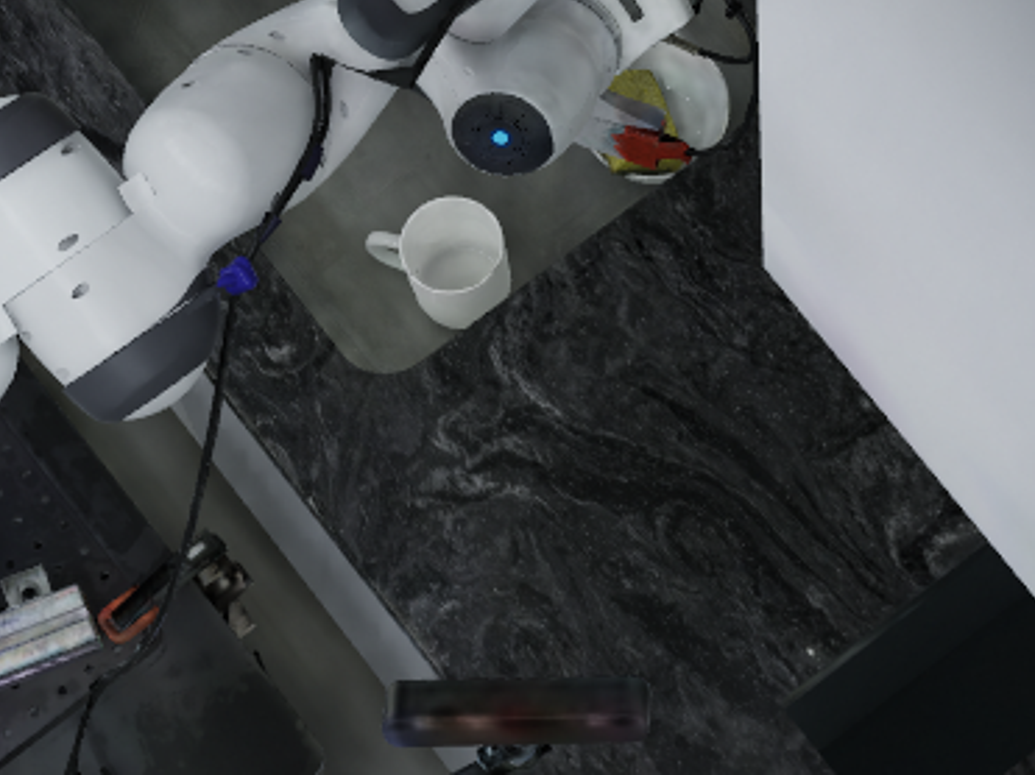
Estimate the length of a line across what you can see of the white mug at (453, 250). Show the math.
True size ≈ 8.4 cm
Endpoints: (413, 289), (491, 215)
Size in pixels = √((491 − 413)² + (289 − 215)²) = 108 px
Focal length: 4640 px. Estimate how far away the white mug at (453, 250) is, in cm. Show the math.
Distance = focal length × true size / size in pixels = 4640 × 8.4 / 108 = 360.9 cm
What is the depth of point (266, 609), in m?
4.263
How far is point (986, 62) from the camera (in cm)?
216.3
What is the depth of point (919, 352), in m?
2.700
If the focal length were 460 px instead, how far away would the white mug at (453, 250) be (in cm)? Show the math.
Distance = focal length × true size / size in pixels = 460 × 8.4 / 108 = 35.8 cm
